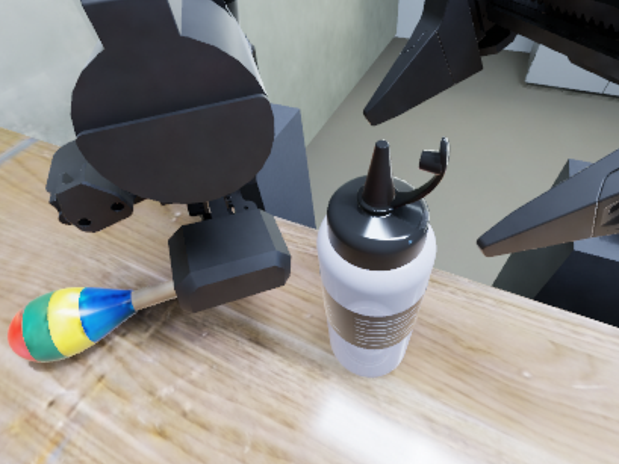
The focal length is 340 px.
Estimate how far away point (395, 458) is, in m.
0.220
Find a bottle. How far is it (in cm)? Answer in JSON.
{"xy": [392, 298], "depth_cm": 15.8}
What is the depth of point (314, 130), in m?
1.848
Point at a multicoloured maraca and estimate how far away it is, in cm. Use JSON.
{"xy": [55, 339], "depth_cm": 25.0}
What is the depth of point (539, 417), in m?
0.230
